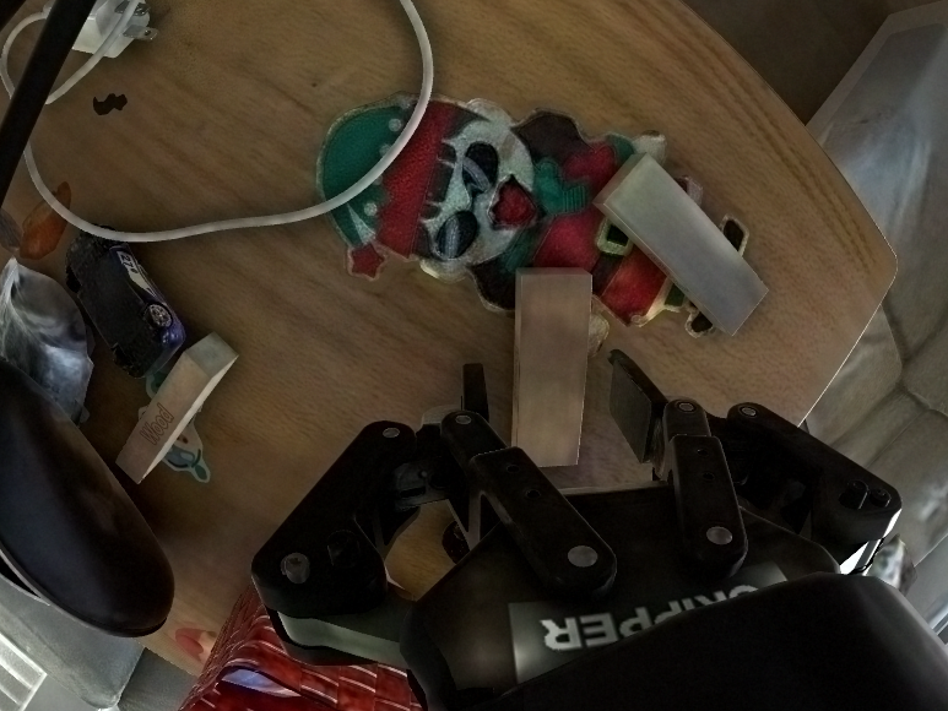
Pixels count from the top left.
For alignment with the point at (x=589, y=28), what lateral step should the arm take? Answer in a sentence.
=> The sideways correction needed to align the end effector with the point at (x=589, y=28) is 0.017 m right.
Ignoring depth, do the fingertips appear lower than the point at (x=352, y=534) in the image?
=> No.
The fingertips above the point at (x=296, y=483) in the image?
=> Yes.
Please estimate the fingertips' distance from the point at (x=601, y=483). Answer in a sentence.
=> The separation between the fingertips and the point at (x=601, y=483) measures 0.066 m.
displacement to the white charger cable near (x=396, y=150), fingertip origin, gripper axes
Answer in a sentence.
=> For the jaws to reach the white charger cable near (x=396, y=150), they need to travel 0.052 m left, 0.083 m up and 0.007 m forward.
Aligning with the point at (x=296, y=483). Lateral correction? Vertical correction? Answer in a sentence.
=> In its own frame, the gripper should go toward the point at (x=296, y=483) by 0.105 m left and 0.055 m down.
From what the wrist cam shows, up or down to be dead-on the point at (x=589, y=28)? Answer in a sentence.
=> To point straight at the point at (x=589, y=28), the robot's hand shifts in its camera picture up.
